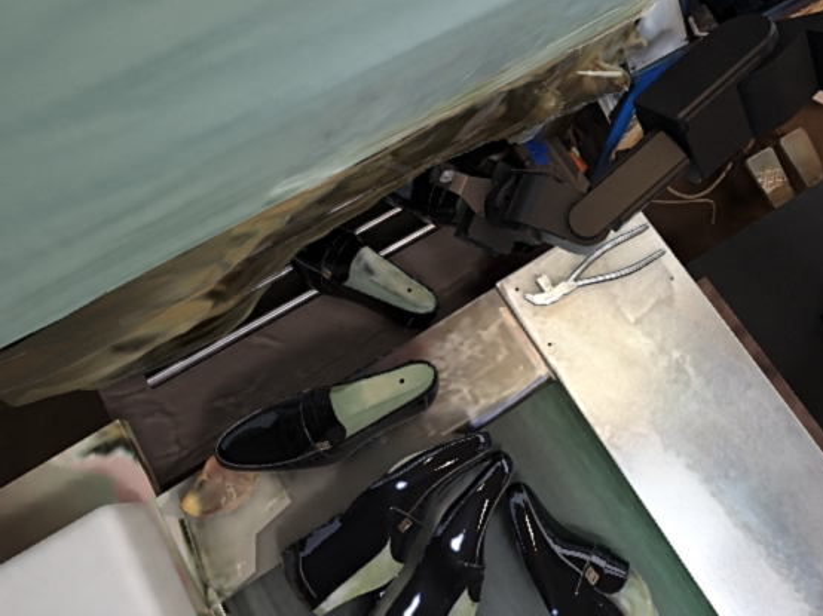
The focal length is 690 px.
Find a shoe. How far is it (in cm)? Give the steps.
Position in the image: (392, 527)
Edge pixels: (295, 596), (491, 447)
Size in the image = sqrt((491 - 295)^2 + (596 - 447)^2) = 246 px
Actual size ≈ 26.3 cm
Depth = focal length * actual size / size in the image = 690 * 26.3 / 246 = 73.8 cm
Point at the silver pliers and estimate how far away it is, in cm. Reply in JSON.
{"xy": [553, 296], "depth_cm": 87.6}
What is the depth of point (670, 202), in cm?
174.0
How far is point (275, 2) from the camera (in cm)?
39.8
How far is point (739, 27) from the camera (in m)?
0.770
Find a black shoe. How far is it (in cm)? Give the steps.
Position in the image: (357, 404)
Edge pixels: (217, 461), (439, 387)
Size in the image = sqrt((439 - 217)^2 + (461 - 387)^2) = 234 px
Actual size ≈ 26.4 cm
Depth = focal length * actual size / size in the image = 690 * 26.4 / 234 = 77.8 cm
